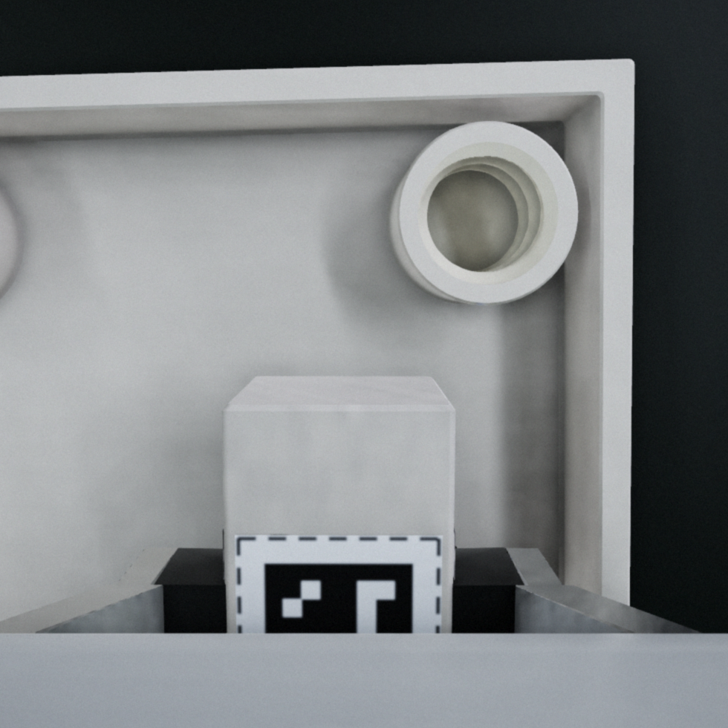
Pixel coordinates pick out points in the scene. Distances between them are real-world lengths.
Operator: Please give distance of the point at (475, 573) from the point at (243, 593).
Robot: Around 3.1 cm.
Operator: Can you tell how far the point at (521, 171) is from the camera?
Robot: Around 14.7 cm.
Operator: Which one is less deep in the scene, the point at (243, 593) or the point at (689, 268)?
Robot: The point at (243, 593).
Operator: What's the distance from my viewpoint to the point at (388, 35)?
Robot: Around 16.6 cm.
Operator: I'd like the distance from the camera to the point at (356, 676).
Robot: Around 6.0 cm.
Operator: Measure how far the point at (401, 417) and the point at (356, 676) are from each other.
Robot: Around 4.3 cm.
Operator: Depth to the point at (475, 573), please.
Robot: Around 10.6 cm.
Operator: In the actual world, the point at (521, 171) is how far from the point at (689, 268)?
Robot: Around 5.2 cm.
